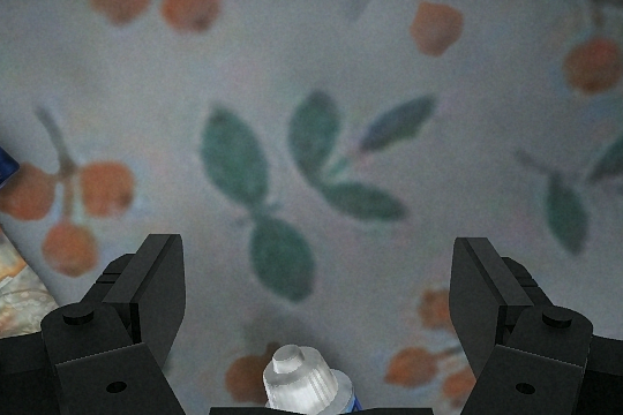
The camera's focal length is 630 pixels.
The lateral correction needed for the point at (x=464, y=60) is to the right.
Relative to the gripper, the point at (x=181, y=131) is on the left.
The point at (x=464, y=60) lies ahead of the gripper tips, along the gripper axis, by 0.08 m.
